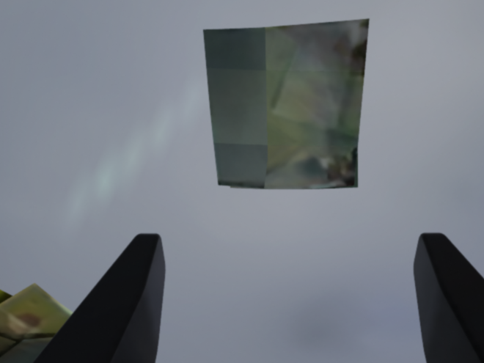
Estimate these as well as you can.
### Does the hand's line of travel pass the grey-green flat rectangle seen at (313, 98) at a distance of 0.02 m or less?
Yep.

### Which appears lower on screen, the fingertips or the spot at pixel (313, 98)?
The fingertips are lower in the camera image.

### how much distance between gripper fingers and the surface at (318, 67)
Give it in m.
Looks like 0.047 m.

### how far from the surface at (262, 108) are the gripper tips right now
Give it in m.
It measures 0.044 m.

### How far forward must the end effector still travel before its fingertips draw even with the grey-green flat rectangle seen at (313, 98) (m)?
0.044 m from the fingertips.

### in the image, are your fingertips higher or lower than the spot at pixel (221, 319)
In the image, the fingertips appear higher than the spot at pixel (221, 319).

